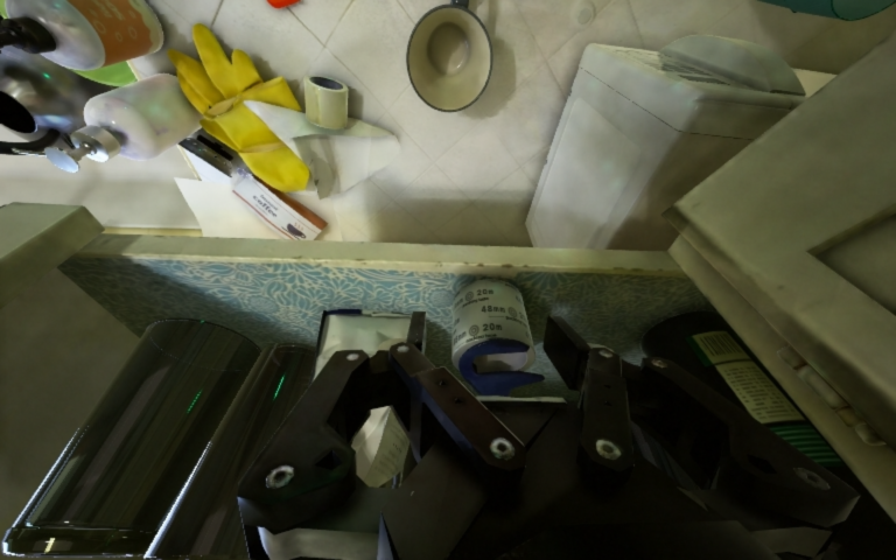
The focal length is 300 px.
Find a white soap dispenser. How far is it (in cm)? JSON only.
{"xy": [125, 112], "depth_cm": 34.2}
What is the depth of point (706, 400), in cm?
9.6
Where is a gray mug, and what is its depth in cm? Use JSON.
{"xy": [459, 50], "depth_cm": 40.1}
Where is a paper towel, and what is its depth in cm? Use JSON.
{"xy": [357, 149], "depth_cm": 49.9}
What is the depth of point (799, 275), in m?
0.135
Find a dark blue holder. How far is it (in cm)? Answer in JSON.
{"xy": [497, 356], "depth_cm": 21.3}
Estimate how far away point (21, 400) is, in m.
0.182
